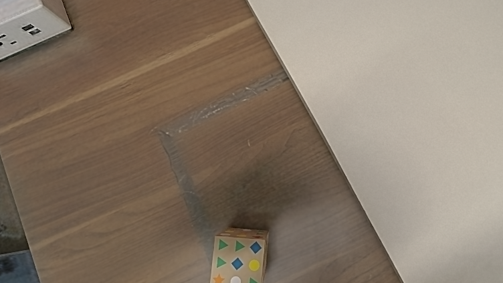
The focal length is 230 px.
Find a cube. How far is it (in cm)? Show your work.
Pixel: (247, 258)
Endpoints: (212, 257), (266, 262)
Apparent span = √((266 - 212)² + (262 - 257)²) = 54 px
True span ≈ 5.9 cm
Distance = focal length · true span / apparent span = 230 · 5.9 / 54 = 25.1 cm
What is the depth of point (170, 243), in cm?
30.2
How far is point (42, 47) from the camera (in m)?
0.340
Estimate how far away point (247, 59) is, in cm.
33.2
